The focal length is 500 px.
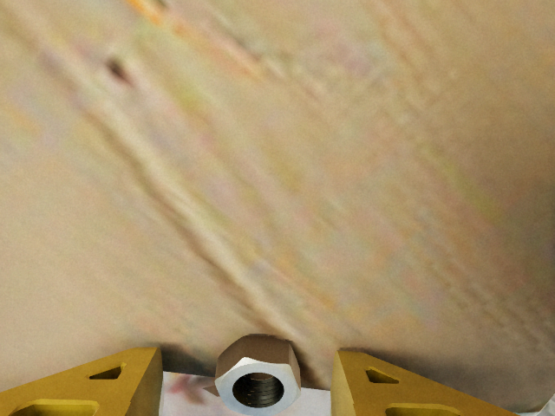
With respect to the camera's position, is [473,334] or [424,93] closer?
[424,93]

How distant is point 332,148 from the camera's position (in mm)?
74

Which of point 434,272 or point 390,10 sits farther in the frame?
point 434,272

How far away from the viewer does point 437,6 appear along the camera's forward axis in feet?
0.21

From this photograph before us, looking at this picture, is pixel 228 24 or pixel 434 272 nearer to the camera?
pixel 228 24

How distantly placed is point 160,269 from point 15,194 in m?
0.03

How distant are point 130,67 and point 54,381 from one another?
1.87 inches

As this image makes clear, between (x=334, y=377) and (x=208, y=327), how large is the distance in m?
0.03

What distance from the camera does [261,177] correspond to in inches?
2.99

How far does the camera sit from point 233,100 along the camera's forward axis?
0.07 m

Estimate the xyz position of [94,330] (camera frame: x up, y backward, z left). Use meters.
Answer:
(-0.022, -0.091, 0.033)

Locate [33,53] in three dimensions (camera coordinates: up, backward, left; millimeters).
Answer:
(21, -67, 32)

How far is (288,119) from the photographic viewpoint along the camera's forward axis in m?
0.07

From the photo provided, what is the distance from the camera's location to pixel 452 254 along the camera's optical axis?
0.273ft

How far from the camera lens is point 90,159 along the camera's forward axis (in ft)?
0.24

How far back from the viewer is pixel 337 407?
8.7cm

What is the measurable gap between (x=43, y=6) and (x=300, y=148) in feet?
0.13

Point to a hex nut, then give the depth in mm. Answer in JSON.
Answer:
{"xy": [257, 359], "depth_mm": 86}
